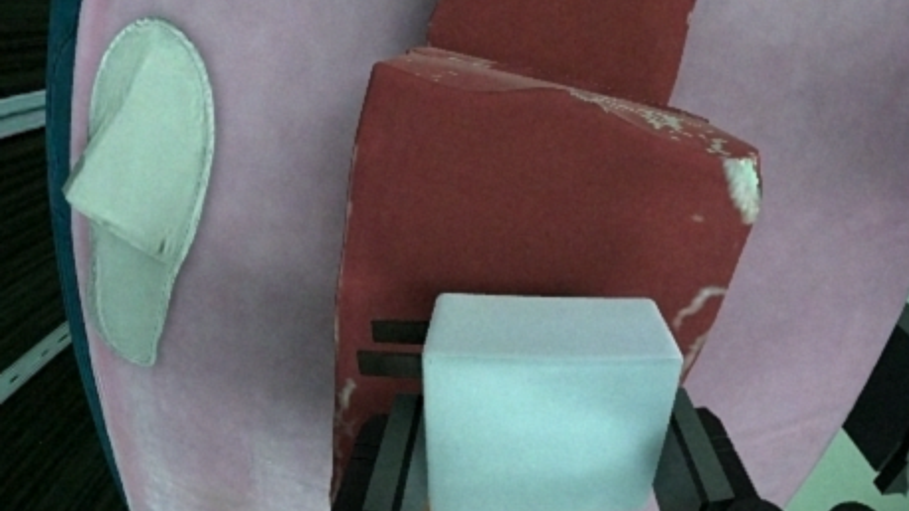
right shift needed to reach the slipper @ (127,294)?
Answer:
no
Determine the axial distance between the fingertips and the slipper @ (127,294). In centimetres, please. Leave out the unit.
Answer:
19.4
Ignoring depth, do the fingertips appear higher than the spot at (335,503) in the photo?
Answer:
yes
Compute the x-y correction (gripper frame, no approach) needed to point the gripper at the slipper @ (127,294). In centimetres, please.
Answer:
30.2 left; 8.4 down
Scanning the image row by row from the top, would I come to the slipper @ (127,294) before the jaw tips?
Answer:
yes
